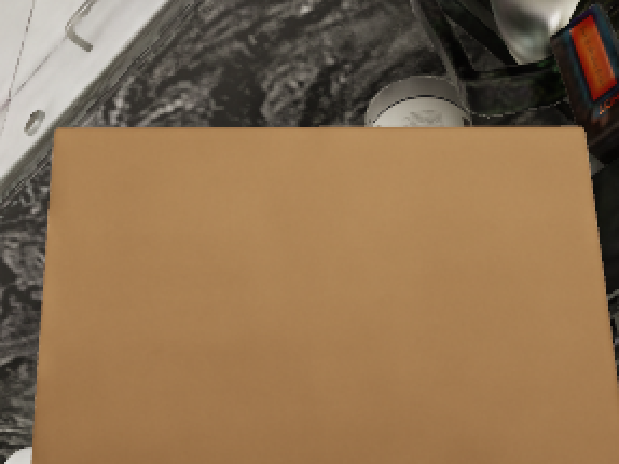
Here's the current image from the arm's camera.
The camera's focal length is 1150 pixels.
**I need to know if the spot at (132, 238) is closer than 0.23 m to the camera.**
Yes

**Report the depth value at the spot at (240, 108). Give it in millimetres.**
860

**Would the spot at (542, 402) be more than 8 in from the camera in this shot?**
No

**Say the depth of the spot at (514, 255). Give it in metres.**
0.158

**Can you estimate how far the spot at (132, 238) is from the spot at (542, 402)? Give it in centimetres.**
5.9

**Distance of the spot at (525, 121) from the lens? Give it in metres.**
0.875

